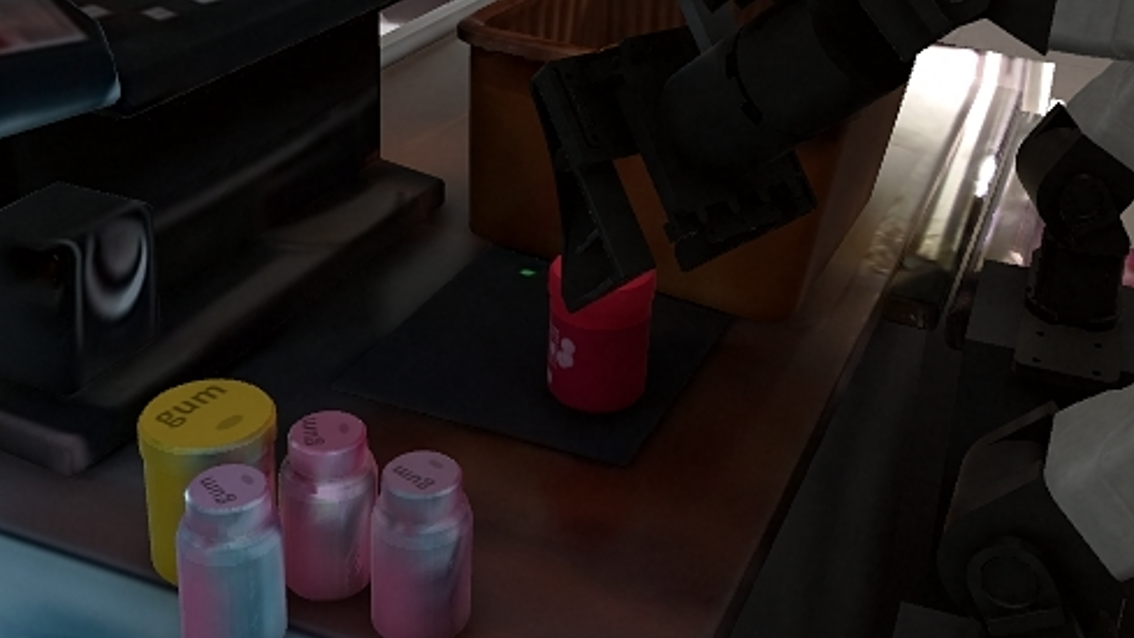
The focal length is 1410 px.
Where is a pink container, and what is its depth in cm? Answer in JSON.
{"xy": [235, 583], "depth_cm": 63.7}
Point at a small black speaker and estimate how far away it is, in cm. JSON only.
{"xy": [31, 323], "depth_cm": 79.7}
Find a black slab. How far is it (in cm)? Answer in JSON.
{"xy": [467, 342], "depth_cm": 94.7}
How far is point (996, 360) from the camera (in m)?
1.00
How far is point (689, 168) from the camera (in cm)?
62.3
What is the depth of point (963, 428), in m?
1.02
